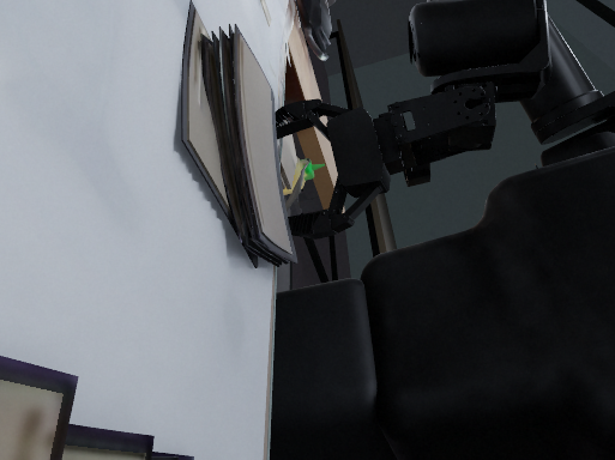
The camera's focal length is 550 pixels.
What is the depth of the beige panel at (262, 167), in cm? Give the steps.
True size ~ 18.7 cm
Endpoints: (245, 39), (275, 253)
Size in the image = sqrt((275 - 245)**2 + (253 - 39)**2) = 216 px
Distance = focal length * true size / size in the image = 550 * 18.7 / 216 = 47.6 cm
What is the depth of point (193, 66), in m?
0.443
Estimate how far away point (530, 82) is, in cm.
52.4
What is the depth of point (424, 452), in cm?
49.2
